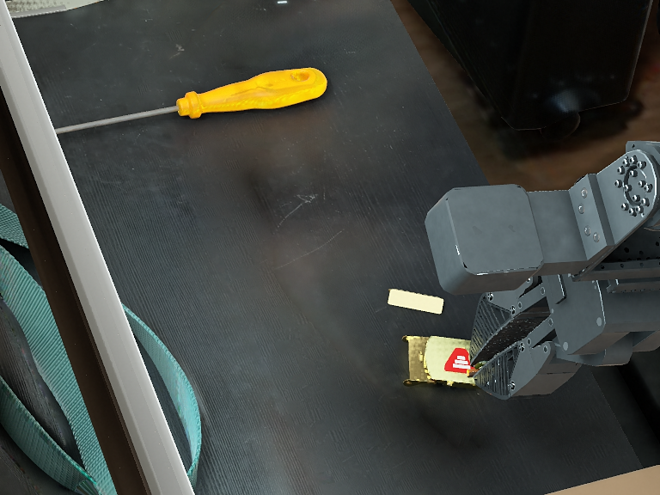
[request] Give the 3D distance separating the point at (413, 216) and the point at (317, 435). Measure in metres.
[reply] 0.2m
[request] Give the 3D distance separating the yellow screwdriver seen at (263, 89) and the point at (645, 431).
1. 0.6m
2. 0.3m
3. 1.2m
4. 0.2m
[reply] 1.
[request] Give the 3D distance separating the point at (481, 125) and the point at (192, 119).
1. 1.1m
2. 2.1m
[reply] 1.
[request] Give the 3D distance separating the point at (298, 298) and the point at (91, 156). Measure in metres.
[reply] 0.2m
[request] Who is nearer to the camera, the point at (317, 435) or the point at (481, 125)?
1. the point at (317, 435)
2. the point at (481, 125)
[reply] 1.
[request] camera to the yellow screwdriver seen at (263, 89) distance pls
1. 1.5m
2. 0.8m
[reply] 1.
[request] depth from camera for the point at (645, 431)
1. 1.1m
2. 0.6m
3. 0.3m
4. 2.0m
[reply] 4.
